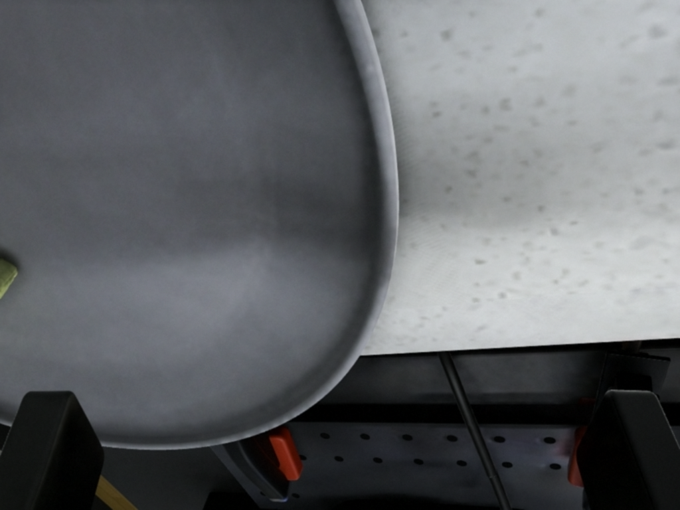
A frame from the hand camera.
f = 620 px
Which is closer to where the photo was taken from, the point at <505, 49> or the point at <612, 251>? the point at <505, 49>
Any idea how far the point at <505, 49> is from the point at <665, 48>? A rough figure will do. about 3 centimeters
Estimate the distance that separates the point at <612, 251> and the point at <60, 86>. A rough figure will do. about 14 centimeters
Quick one: depth of the point at <60, 86>? A rough figure will do. about 14 centimeters
What distance separates the point at <449, 6> from the point at <543, 406>? A rough figure will do. about 25 centimeters
At what distance from the camera does the point at <449, 6> appear? A rough figure will do. about 12 centimeters
